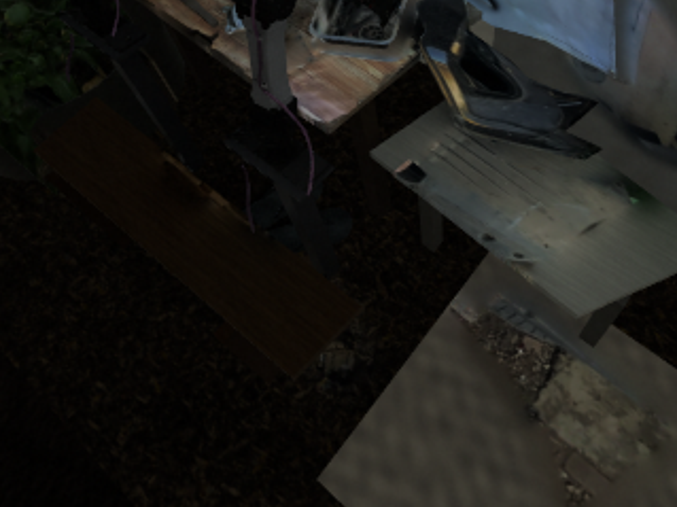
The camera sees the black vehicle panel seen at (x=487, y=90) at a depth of 1.32m.
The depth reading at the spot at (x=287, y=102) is 1.11m.
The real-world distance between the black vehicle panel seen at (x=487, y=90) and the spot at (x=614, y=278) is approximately 0.51m.
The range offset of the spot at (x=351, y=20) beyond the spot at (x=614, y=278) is 0.19m.
